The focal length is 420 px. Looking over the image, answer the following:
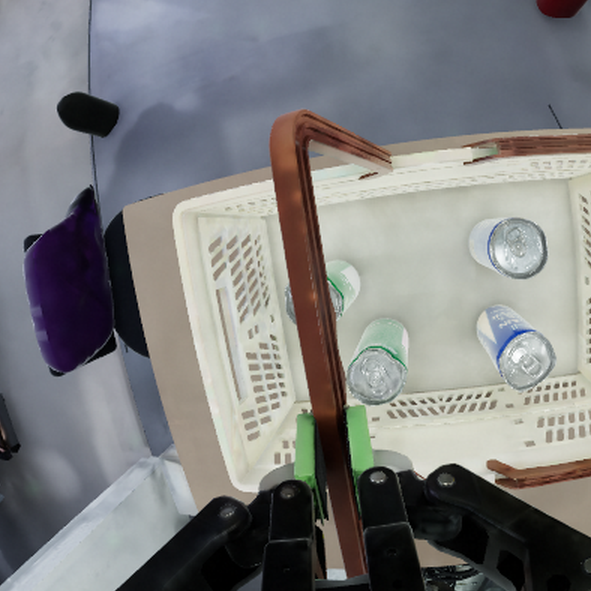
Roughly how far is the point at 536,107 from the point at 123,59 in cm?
160.2

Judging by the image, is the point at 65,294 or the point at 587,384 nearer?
the point at 587,384

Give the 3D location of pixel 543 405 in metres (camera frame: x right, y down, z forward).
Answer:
(0.251, 0.112, 0.359)

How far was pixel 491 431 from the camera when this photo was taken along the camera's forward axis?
340 mm

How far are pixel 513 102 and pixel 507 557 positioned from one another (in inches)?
55.43

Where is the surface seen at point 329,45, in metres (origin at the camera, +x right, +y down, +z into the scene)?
(0.092, -0.862, 1.257)

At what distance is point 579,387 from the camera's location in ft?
1.224

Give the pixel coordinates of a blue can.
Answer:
(516, 236)

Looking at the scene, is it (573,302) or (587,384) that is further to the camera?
(573,302)

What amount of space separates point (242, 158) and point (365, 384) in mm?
1217

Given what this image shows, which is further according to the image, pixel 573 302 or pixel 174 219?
pixel 573 302

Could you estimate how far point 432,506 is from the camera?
99 mm

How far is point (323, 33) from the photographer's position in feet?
4.116

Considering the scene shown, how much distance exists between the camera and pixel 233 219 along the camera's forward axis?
15.51 inches

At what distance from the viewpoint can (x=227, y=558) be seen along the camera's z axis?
0.114 metres

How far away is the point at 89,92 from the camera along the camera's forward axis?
153.4cm

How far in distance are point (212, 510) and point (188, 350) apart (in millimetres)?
465

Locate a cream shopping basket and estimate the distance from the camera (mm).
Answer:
(402, 204), 443 mm

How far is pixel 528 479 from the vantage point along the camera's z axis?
256 mm
